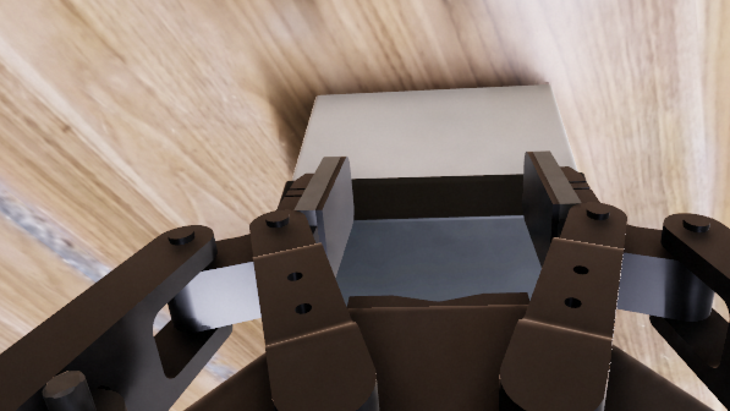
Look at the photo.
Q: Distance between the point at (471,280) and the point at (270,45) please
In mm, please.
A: I get 132 millimeters.
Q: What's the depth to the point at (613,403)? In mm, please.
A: Estimated at 67 millimeters.
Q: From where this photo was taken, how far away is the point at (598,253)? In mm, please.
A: Roughly 87 millimeters.
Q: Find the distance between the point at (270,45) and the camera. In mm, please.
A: I'd estimate 233 millimeters.
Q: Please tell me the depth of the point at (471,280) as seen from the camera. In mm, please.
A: Maybe 205 millimeters.
